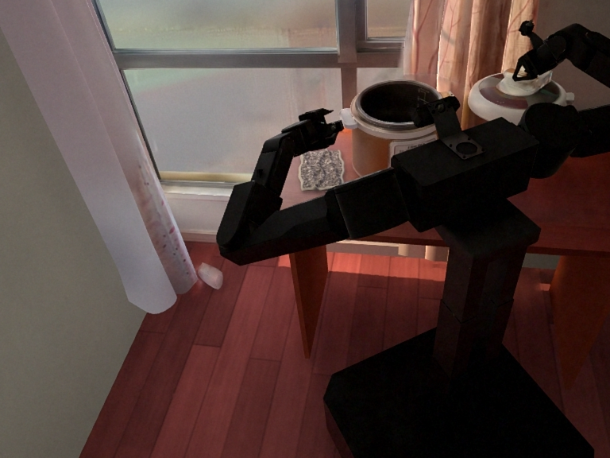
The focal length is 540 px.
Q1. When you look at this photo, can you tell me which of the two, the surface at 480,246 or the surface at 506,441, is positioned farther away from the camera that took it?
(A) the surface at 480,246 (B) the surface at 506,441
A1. B

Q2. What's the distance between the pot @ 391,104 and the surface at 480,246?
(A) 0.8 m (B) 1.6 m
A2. A

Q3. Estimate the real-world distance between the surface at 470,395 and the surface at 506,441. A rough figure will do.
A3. 0.2 m

